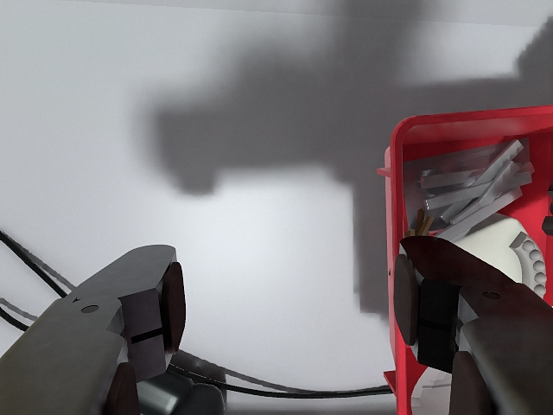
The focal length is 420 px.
In this image, the depth of the surface at x=430, y=230 is roughly 289 millimetres.
The surface at x=102, y=385 lies at a distance from the surface at x=430, y=230 of about 246 millimetres.
In this image, the depth of the surface at x=404, y=351 is roughly 234 millimetres.
Of the surface at x=102, y=385 and the surface at x=426, y=268, the more distant from the viewpoint is the surface at x=426, y=268.
Measured point to point, the surface at x=488, y=269 and the surface at x=426, y=268 are 21 millimetres apart.
From the camera's viewpoint, the farther of the surface at x=395, y=291 and the surface at x=488, y=269 is the surface at x=395, y=291.
The distance between the camera and the surface at x=94, y=309 comes out to 125 millimetres.
The surface at x=94, y=309 lies at a distance from the surface at x=404, y=351 of about 175 millimetres.
